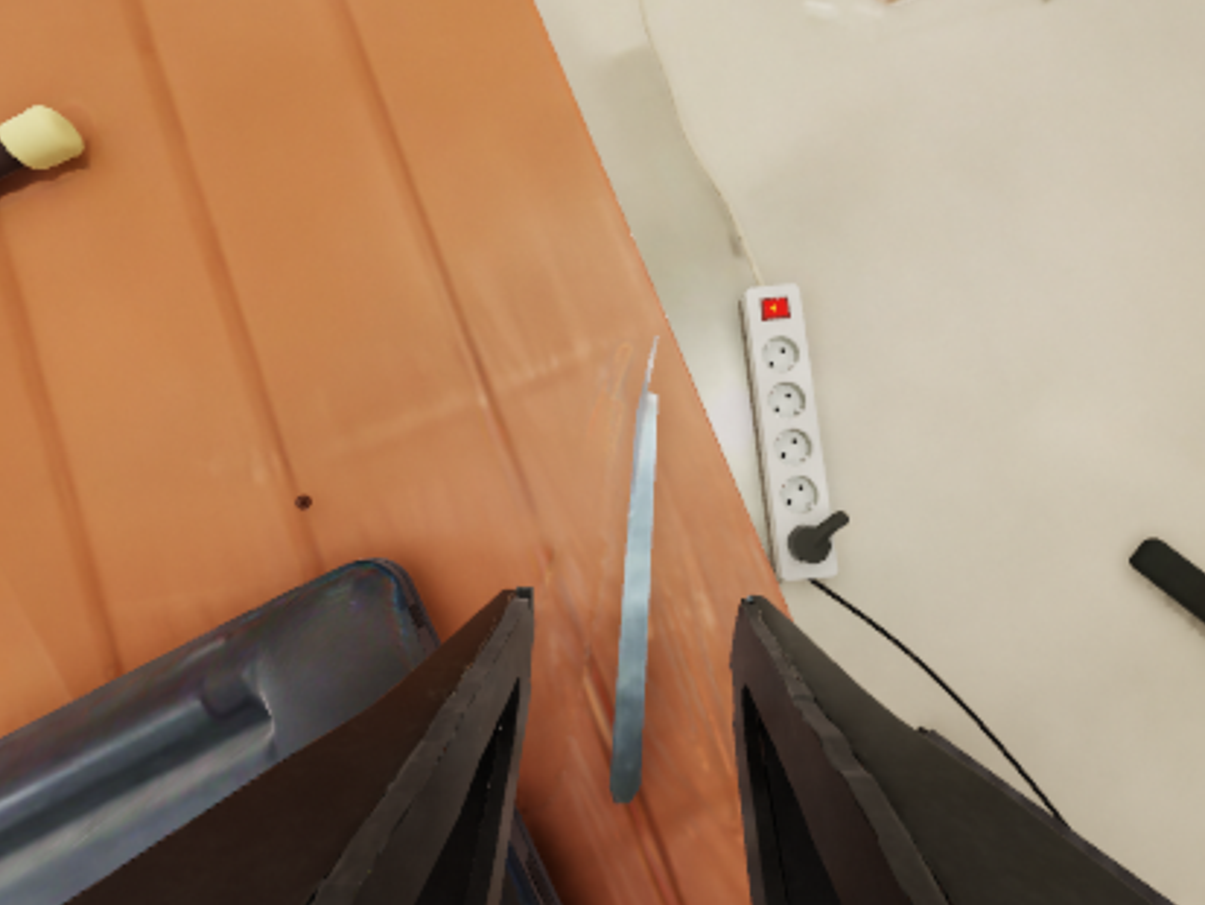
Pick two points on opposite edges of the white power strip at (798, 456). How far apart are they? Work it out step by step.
True size ~ 29.6 cm
Edge pixels: (777, 286), (813, 577)
Size in pixels = sqrt((813 - 777)**2 + (577 - 286)**2) = 293 px
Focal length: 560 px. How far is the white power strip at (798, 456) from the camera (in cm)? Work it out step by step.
Distance from the camera = focal length * true size / size in pixels = 560 * 29.6 / 293 = 56.6 cm
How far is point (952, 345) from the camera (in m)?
0.606
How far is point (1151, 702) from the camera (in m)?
0.561
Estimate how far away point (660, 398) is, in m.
0.155
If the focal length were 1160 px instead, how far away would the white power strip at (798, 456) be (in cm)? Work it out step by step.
Distance from the camera = focal length * true size / size in pixels = 1160 * 29.6 / 293 = 117.2 cm
